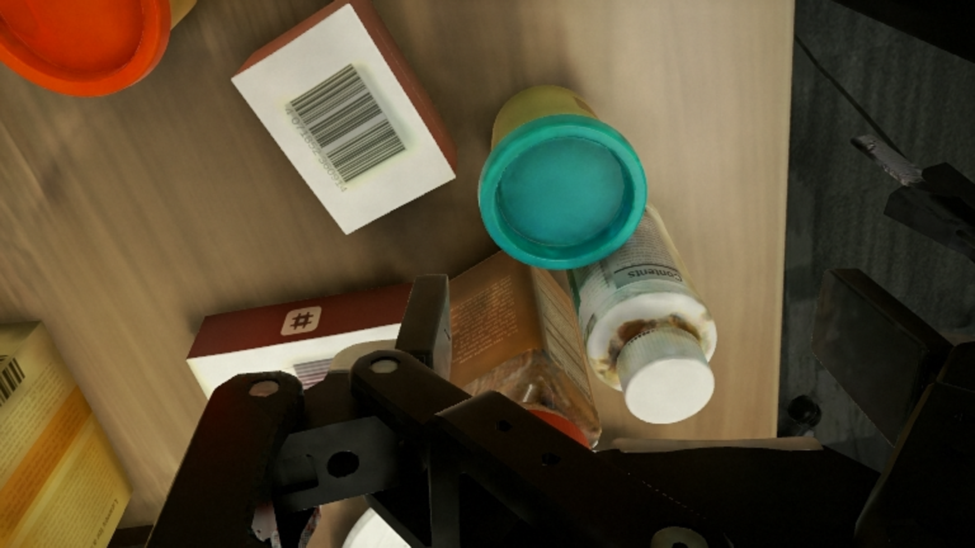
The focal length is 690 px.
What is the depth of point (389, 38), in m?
0.231
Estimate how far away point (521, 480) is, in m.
0.082
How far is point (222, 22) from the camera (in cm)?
23.4
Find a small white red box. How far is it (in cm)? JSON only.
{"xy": [349, 141], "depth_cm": 22.8}
